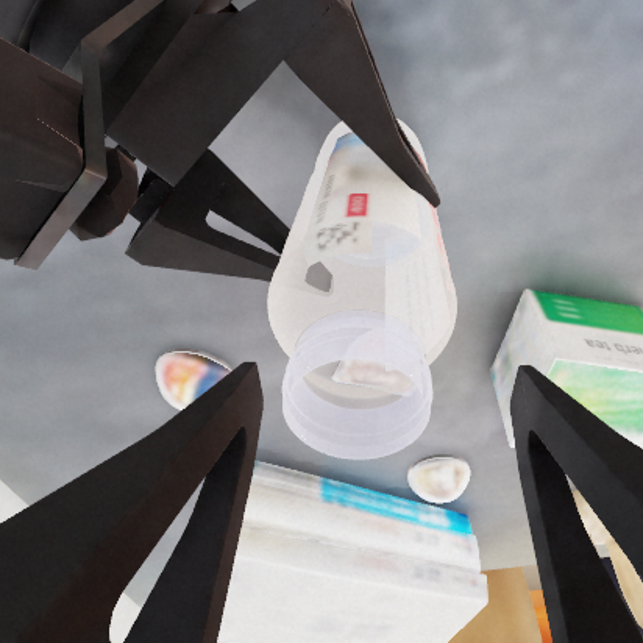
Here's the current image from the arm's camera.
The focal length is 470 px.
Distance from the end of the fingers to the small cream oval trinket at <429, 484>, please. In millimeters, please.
352 millimeters.

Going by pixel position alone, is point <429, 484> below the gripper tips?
Yes.

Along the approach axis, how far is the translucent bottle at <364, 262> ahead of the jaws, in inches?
1.0 inches.

